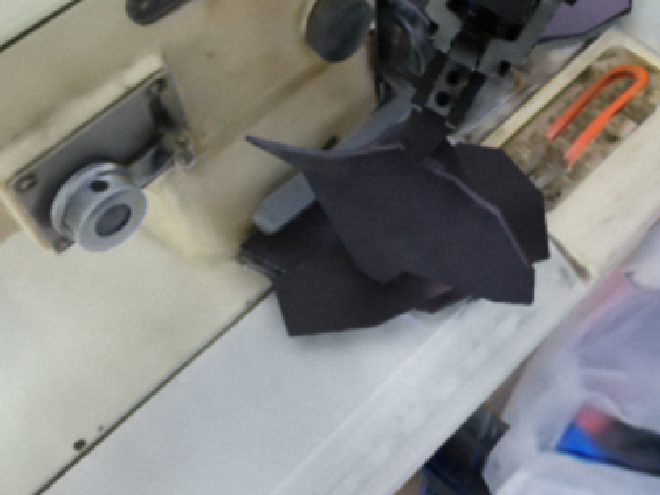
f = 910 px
The distance from the camera to the sewing machine stitch dial at column 109, row 209 comes out to 38cm.
The z-distance from the camera to the orange thread snips at column 571, row 154 is 53cm.
When the point at column 521, row 474 and the point at column 125, row 84 are compared by camera distance, the farther is the point at column 521, row 474.
In camera coordinates, the point at column 86, row 334 has a depth of 51cm.
The depth of the point at column 29, row 369 is 50cm.
